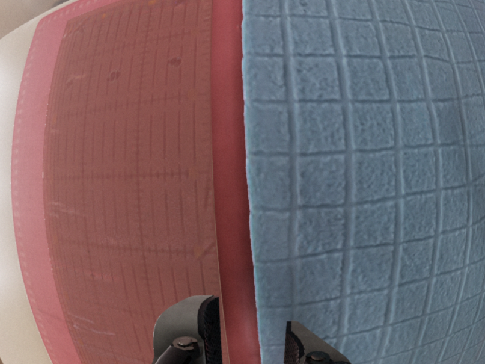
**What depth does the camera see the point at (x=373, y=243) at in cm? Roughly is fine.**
~13 cm.

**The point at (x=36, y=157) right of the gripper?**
No.

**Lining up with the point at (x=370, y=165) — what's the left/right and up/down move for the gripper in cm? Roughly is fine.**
7 cm to the right, 9 cm up.

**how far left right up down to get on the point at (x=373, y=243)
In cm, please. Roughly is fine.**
8 cm to the right, 4 cm up.

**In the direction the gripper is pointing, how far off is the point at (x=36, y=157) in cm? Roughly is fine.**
~3 cm.

